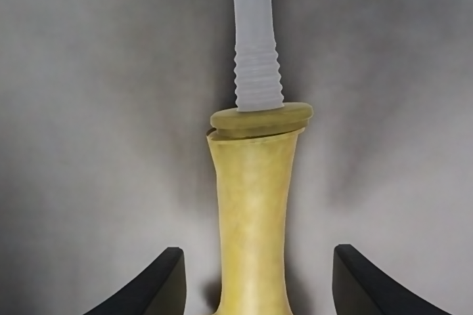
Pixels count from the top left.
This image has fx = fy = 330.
how far ahead along the gripper direction is point (164, 140) Answer: 27 mm
how far do my fingers have to go to hit point (374, 109), each way Answer: right 47 mm, up 55 mm, forward 28 mm
Could you work out how far sideways the hand must move to line up with point (164, 140)? Answer: left 39 mm
